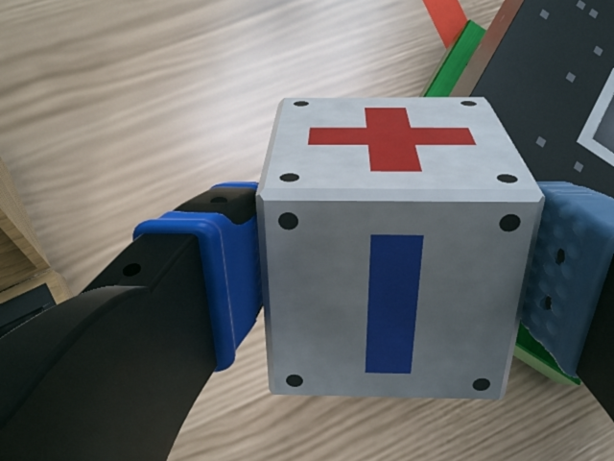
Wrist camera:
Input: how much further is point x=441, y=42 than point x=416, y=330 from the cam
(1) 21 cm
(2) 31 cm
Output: (1) 21 cm
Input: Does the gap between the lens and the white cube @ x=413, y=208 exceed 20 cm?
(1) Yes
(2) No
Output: (2) No
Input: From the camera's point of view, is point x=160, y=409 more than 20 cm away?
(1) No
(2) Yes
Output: (1) No
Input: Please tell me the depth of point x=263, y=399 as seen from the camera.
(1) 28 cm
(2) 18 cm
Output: (1) 28 cm
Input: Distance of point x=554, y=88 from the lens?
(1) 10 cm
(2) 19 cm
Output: (2) 19 cm
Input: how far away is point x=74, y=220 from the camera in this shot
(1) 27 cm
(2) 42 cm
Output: (1) 27 cm
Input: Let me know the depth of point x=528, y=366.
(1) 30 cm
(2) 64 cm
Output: (1) 30 cm
